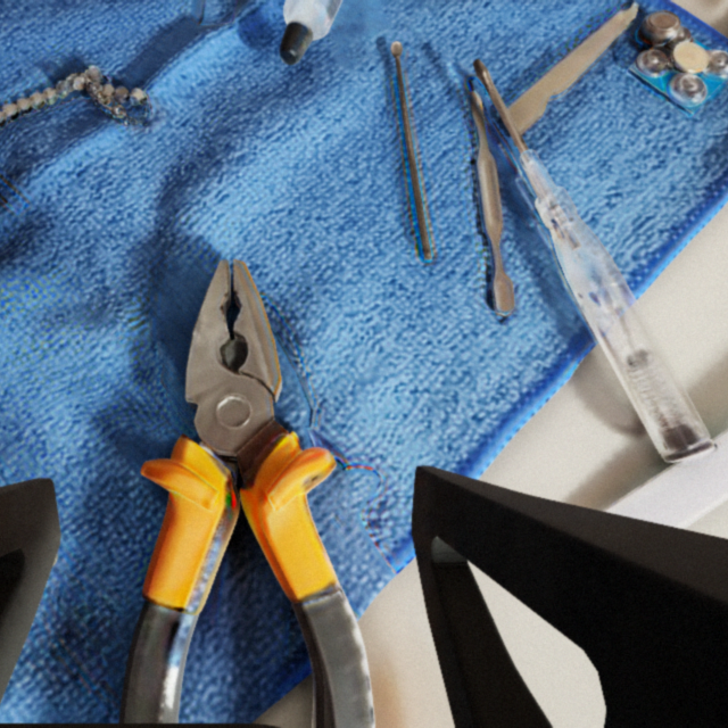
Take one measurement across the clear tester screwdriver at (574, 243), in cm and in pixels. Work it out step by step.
Real size ≈ 13.3 cm
Edges: (475, 59), (685, 446)
Apparent size = √((685 − 475)² + (446 − 59)²) = 440 px
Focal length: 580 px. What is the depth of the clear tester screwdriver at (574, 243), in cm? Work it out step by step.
Depth = focal length × real size / apparent size = 580 × 13.3 / 440 = 17.5 cm
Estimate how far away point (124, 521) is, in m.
0.154
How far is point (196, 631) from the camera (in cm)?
14.7
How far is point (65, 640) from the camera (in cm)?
14.6
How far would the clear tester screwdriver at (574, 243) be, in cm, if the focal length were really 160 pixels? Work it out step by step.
Depth = focal length × real size / apparent size = 160 × 13.3 / 440 = 4.8 cm
